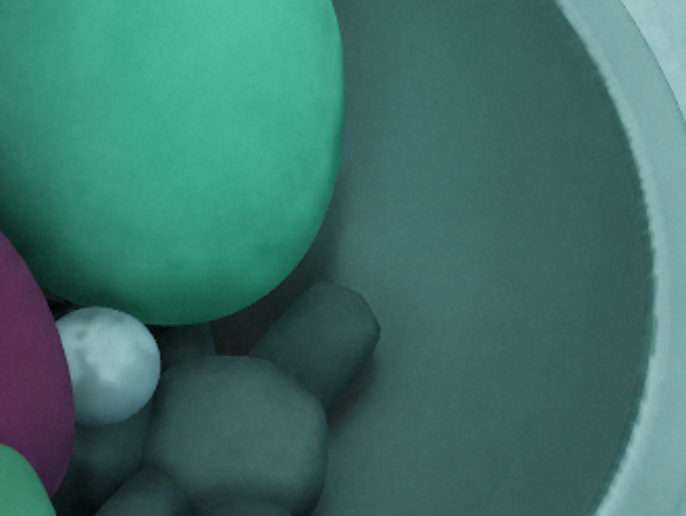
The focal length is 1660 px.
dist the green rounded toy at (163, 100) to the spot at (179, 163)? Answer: About 0.4 in
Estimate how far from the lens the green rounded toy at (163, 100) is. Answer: About 8.9 in
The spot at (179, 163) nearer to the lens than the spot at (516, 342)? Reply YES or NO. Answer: YES
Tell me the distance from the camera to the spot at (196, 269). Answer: About 9.3 in
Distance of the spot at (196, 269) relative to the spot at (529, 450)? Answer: About 2.3 in
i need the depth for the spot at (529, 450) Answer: About 10.0 in
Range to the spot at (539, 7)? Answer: About 10.1 in
